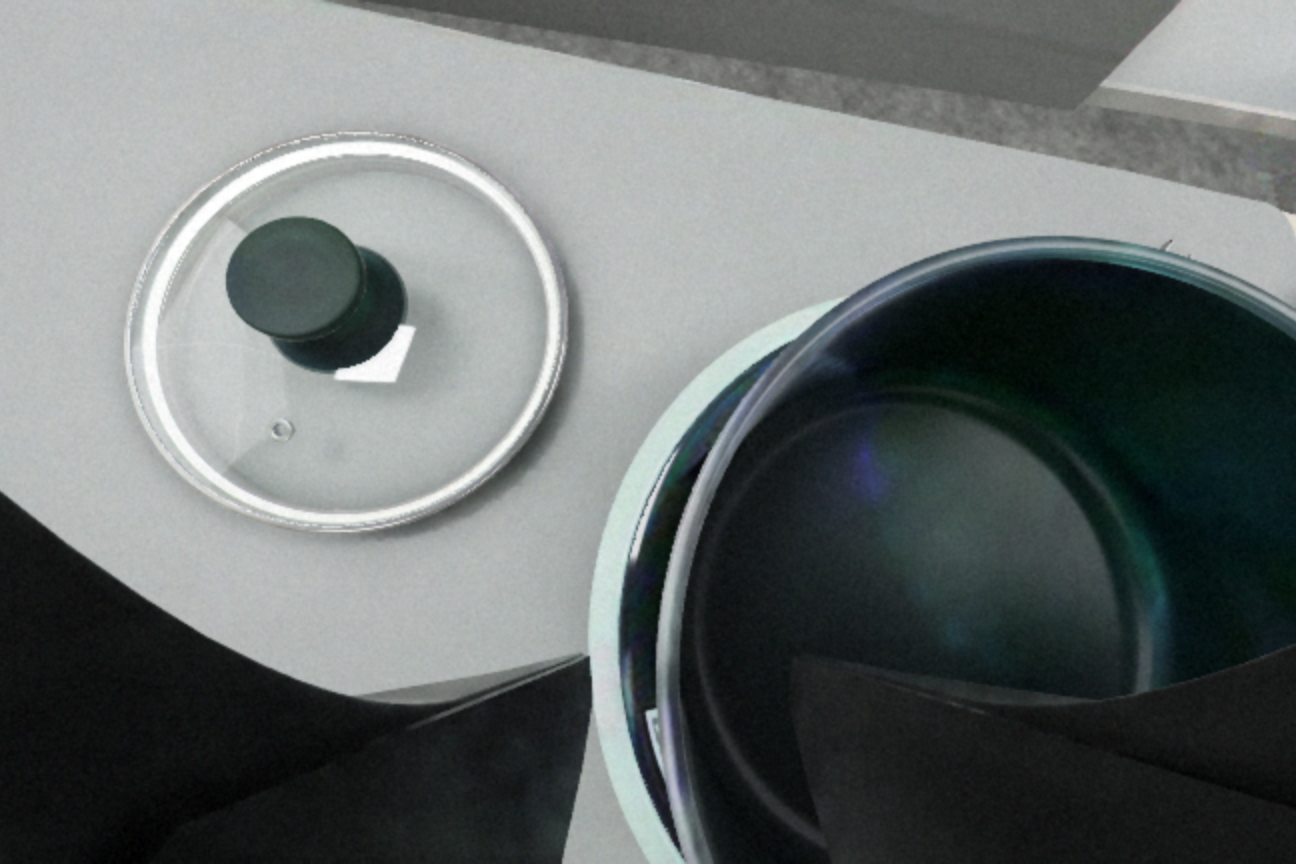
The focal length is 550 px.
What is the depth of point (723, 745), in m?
0.184
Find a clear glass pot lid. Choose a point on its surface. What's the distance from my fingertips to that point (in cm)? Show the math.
Where the fingertips would meet: at (691, 675), depth ≈ 10.6 cm
Clear glass pot lid: at (387, 293), depth ≈ 23.9 cm
Forward = object depth − fingertip depth = 23.9 − 10.6 = 13.3 cm
Right of the fingertips ≈ -12.8 cm
Down from the fingertips ≈ -10.7 cm
Total distance = √(forward² + right² + down²) = √(13.3² + (-12.8)² + (-10.7)²) = 21.3 cm
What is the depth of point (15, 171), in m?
0.275
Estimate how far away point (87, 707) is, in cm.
1.8
